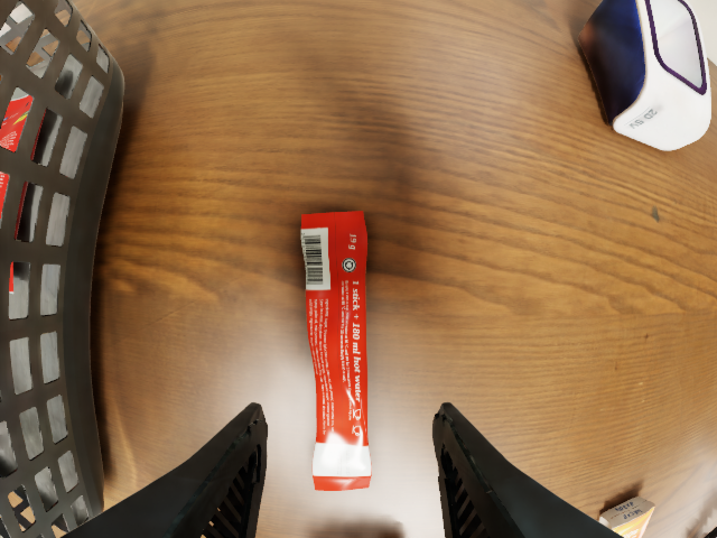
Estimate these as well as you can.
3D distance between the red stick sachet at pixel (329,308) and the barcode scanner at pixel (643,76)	0.242 m
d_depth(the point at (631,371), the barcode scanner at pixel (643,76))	0.045 m
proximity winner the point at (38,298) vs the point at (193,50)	The point at (38,298)
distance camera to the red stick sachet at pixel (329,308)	0.155 m
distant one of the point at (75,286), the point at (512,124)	The point at (512,124)
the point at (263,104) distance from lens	0.168 m
